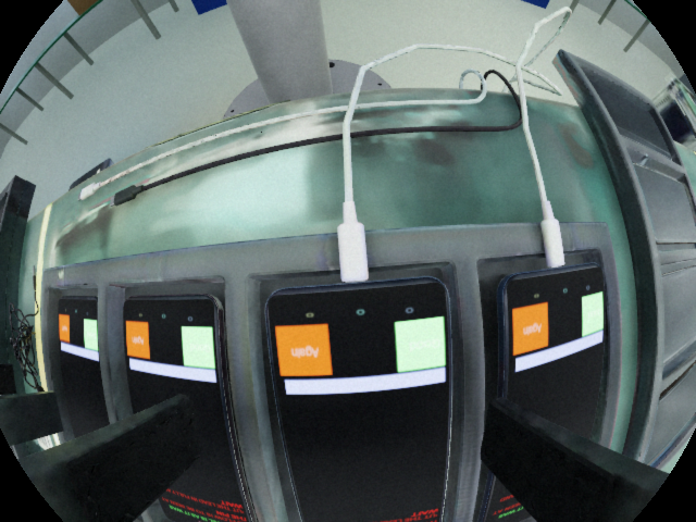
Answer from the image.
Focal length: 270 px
How far back from the lens is the white cable @ [536, 168]? Give it in cm.
Answer:
Its depth is about 10.6 centimetres.
Which would the camera see as farther away: the spot at [374, 332] or the black cable plug @ [119, 196]?
Answer:
The black cable plug @ [119, 196] is the farther one.
In this picture, how far from the camera is the spot at [65, 325]? Give it in cm.
Answer:
11.6 centimetres, roughly.
Which is nearest the camera out of the spot at [213, 314] and the spot at [371, 182]?
Answer:
The spot at [213, 314] sits closer.
Could you estimate how far the spot at [186, 422] is from the camera? Give it in cm.
Answer:
Estimated at 6.1 centimetres.
How far off is the spot at [121, 393] from whoever took this picture? Give it in cm.
Answer:
It's 10.6 centimetres away.
How far does the white cable @ [536, 168] sit from the black cable plug @ [119, 196]? Give it in cm.
Answer:
It's about 26.7 centimetres.
